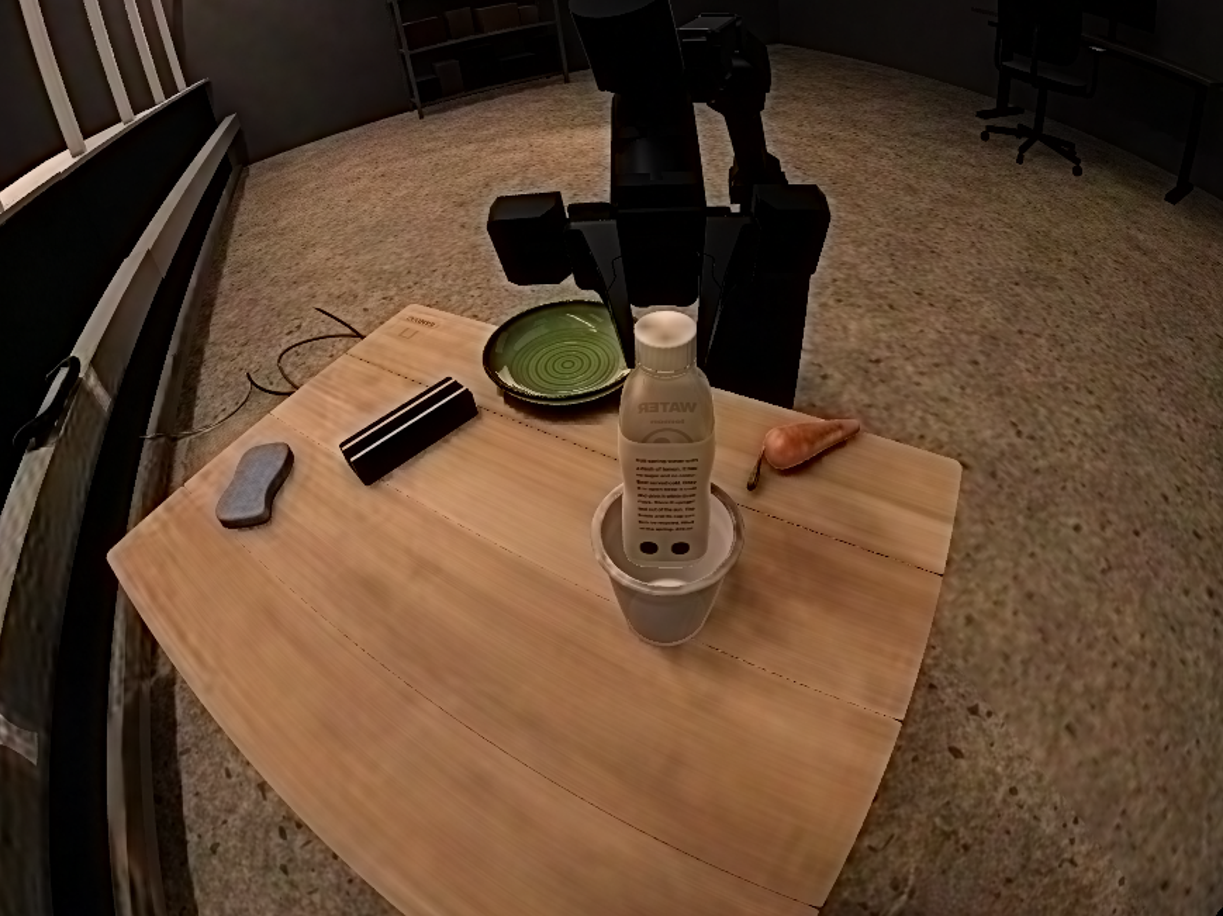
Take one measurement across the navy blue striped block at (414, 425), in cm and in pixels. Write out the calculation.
True size ≈ 15.9 cm
Edge pixels: (350, 467), (468, 391)
Size in pixels = sqrt((468 - 350)^2 + (467 - 391)^2) = 140 px
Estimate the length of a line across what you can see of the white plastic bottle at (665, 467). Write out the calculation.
True size ≈ 5.1 cm
Edge pixels: (620, 467), (713, 467)
Size in pixels = 713 - 620 = 93 px
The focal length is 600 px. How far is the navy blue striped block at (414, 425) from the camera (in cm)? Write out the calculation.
Depth = focal length * true size / size in pixels = 600 * 15.9 / 140 = 68.1 cm
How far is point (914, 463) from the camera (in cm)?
52.6
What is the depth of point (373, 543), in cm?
56.5
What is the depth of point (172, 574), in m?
0.556
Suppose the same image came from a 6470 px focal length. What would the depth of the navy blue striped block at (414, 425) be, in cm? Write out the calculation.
Depth = focal length * true size / size in pixels = 6470 * 15.9 / 140 = 734.8 cm
